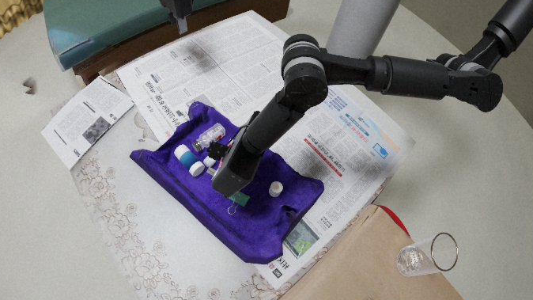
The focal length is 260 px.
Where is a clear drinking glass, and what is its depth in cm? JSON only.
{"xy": [439, 259], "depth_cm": 44.5}
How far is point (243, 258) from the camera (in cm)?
51.3
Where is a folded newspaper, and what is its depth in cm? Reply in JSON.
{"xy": [73, 135], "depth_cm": 60.0}
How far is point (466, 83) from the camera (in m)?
0.328
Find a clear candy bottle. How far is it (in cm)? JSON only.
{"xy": [212, 132], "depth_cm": 63.1}
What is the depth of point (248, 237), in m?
0.524
